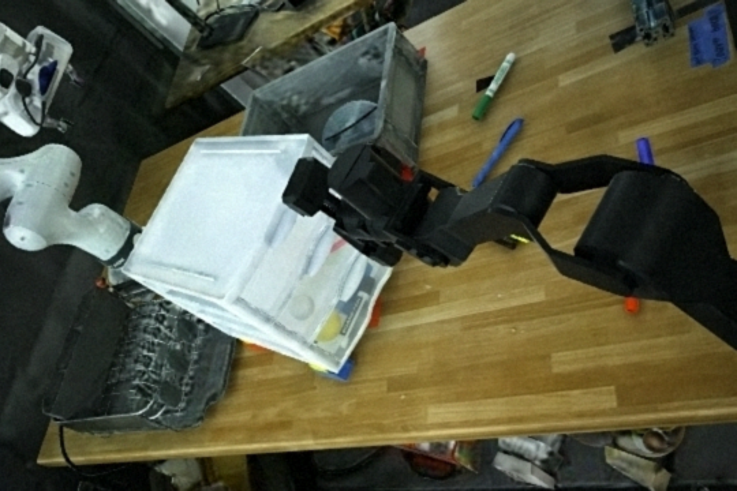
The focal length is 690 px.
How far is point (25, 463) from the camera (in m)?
1.66
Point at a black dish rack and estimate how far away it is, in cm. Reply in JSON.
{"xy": [184, 328], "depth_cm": 127.9}
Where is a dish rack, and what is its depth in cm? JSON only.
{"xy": [86, 349], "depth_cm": 146.0}
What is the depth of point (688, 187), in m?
0.44
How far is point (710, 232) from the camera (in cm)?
45.0
